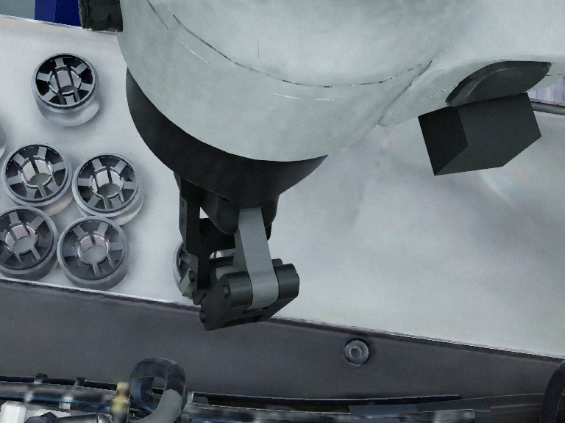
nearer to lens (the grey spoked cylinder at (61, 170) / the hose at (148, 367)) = the hose
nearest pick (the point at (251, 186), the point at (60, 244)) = the point at (251, 186)
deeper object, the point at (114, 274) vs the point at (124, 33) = the point at (114, 274)
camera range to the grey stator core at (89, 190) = 44.6 centimetres
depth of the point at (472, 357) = 44.0 centimetres
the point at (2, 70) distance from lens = 47.9 centimetres
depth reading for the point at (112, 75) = 48.5 centimetres
